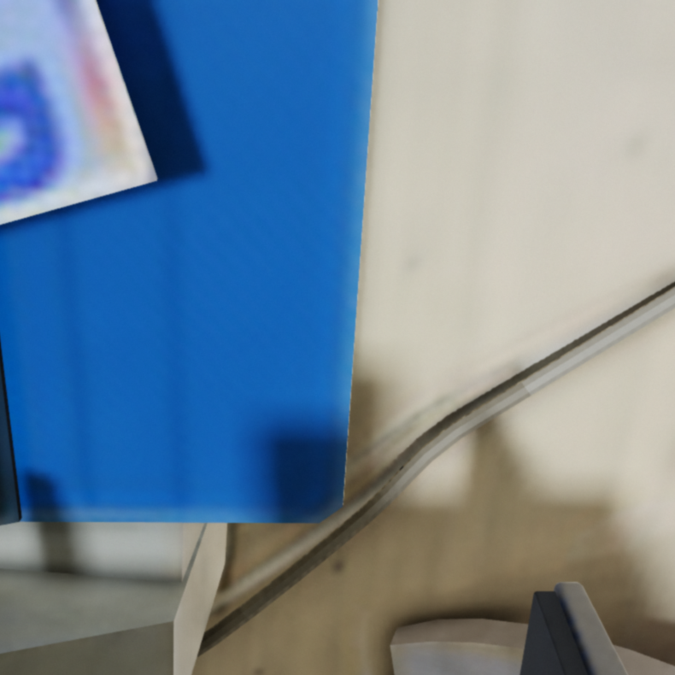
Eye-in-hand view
Teleop check — nudging the hand 20 centimeters forward, would it still be short of the long thin cord?
No.
What's the along-axis gap between the gripper tips and pixel <329, 124>, in cm? Number only.
5.5
For the next grasp on the long thin cord, shift left or shift right?
right
Alignment to pixel <329, 124>, two components please: lateral and vertical. Use cm.
right by 1.5, up by 6.9
